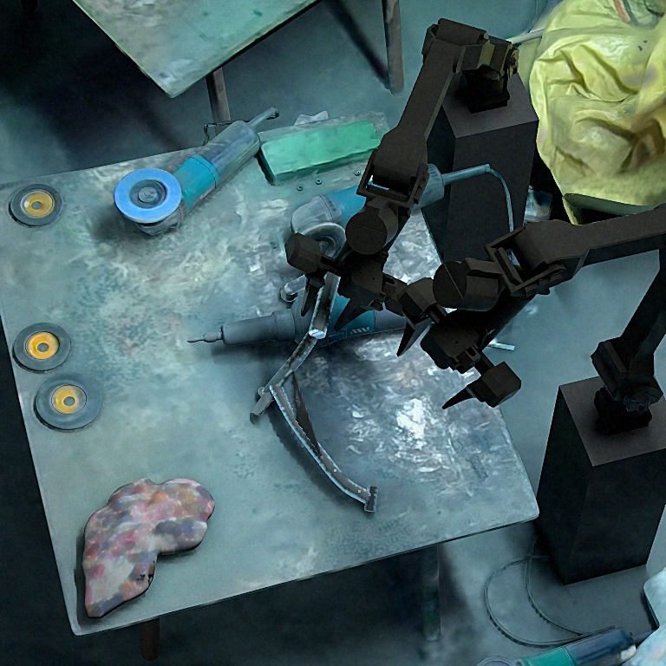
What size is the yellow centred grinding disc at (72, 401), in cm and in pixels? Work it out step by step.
True size ≈ 9.6 cm
Endpoints: (34, 401), (102, 401)
Size in the image = 102 - 34 = 68 px
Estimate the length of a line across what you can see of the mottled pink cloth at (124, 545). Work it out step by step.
True size ≈ 20.6 cm
Endpoints: (85, 580), (197, 482)
Size in the image = √((197 - 85)² + (580 - 482)²) = 149 px
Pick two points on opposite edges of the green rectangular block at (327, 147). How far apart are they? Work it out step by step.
True size ≈ 18.4 cm
Endpoints: (263, 163), (377, 135)
Size in the image = √((377 - 263)² + (163 - 135)²) = 117 px
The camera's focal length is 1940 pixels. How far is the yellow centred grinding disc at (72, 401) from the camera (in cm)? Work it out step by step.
Distance from the camera = focal length × true size / size in the image = 1940 × 9.6 / 68 = 273.9 cm
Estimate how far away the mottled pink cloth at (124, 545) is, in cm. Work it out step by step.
Distance from the camera = focal length × true size / size in the image = 1940 × 20.6 / 149 = 268.2 cm
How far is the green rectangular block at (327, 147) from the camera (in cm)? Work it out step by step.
Distance from the camera = focal length × true size / size in the image = 1940 × 18.4 / 117 = 305.1 cm
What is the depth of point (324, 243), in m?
2.885
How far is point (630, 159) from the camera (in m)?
3.156
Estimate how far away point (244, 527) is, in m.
2.670
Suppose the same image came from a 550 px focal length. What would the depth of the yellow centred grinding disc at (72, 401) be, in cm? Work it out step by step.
Distance from the camera = focal length × true size / size in the image = 550 × 9.6 / 68 = 77.6 cm
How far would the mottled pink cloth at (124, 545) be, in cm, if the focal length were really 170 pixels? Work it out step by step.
Distance from the camera = focal length × true size / size in the image = 170 × 20.6 / 149 = 23.5 cm
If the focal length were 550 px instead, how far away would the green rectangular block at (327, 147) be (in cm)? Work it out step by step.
Distance from the camera = focal length × true size / size in the image = 550 × 18.4 / 117 = 86.5 cm
